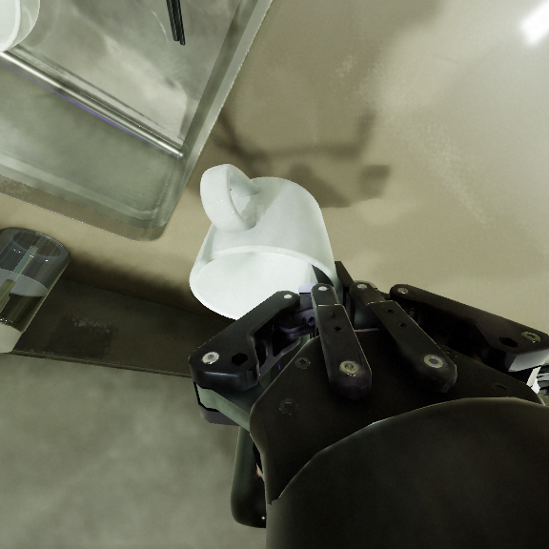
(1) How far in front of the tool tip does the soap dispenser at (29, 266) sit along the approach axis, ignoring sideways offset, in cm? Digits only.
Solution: 9.3
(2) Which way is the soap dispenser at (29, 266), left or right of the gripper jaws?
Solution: left
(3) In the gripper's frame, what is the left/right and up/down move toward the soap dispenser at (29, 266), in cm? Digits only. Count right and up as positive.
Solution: (-28.0, -2.5)
